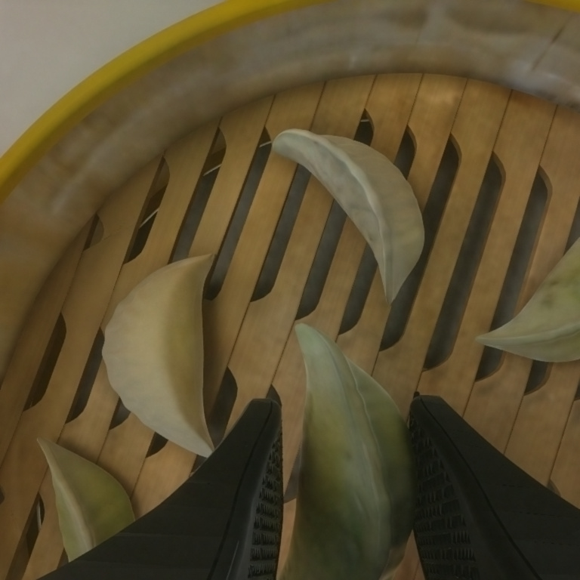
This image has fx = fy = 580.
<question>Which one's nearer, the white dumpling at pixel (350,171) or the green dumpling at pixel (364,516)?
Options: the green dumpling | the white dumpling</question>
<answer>the green dumpling</answer>
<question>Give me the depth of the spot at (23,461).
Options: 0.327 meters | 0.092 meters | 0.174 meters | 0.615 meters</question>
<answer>0.174 meters</answer>
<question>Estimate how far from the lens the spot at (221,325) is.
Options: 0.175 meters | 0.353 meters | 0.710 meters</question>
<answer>0.175 meters</answer>
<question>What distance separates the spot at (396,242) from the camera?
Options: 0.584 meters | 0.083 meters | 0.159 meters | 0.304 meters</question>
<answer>0.159 meters</answer>
